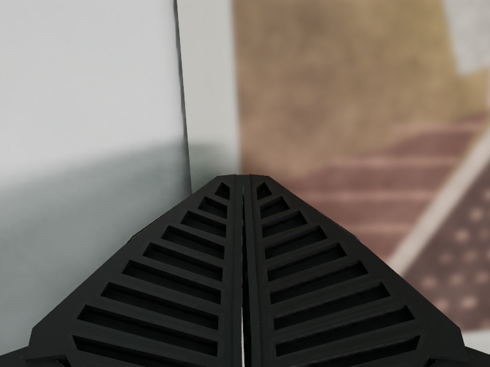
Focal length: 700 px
How much lateral travel brings the tool tip in line with the surface at (353, 151)? In millimetres, please.
Answer:
right 22 mm
Is it a move to the right to line the TCP up with the surface at (434, 39)?
Answer:
yes
To have my jaws aim straight at the surface at (434, 39), which way in my camera view: up or down?
Answer:
up
What distance lies between the surface at (397, 224) and the tips of the gripper? In millimetres, please.
Answer:
39 mm
How far into the scene is the surface at (353, 151), counting from the camera? In millimetres, please.
Answer:
140 mm
how far do the fingers have to go forward to get to the surface at (434, 39)
In millimetres, please.
Answer:
32 mm
